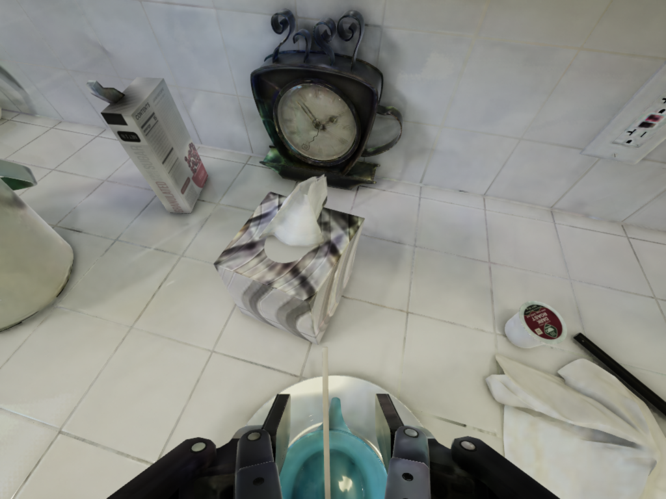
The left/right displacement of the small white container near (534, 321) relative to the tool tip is twenty-three centimetres right.
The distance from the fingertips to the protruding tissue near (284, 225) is sixteen centimetres.
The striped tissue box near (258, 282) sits twelve centimetres from the gripper's fingertips.
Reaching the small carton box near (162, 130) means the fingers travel twenty-three centimetres left, twenty-seven centimetres up and twenty centimetres forward.
